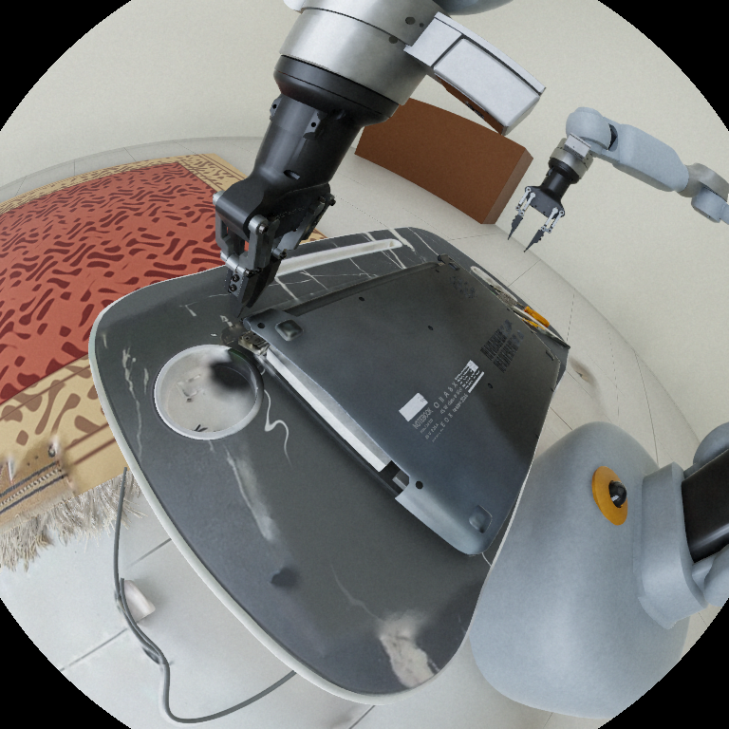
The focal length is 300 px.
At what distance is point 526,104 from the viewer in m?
0.07

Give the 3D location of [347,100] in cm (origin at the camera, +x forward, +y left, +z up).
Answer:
(9.6, 0.7, 11.8)

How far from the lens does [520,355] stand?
0.33 m

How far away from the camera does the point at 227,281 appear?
20.0cm

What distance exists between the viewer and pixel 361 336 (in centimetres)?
24.0

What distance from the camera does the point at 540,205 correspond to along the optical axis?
0.45 metres

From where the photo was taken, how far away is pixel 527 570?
0.27 metres

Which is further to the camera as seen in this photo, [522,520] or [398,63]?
[522,520]

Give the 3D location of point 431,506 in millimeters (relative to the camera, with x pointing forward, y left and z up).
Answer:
(168, -42, -88)

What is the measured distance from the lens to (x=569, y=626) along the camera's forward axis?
0.582 feet

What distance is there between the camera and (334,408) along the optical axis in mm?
204

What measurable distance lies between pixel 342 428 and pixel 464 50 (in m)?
0.22

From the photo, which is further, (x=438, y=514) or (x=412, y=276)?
(x=412, y=276)

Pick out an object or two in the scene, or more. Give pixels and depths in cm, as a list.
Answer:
- black laptop (413,370): 23.8 cm

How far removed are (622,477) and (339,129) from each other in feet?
1.80

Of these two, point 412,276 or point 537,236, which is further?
point 537,236

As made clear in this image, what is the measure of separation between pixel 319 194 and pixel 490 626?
1.684ft

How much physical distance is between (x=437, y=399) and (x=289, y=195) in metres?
0.18
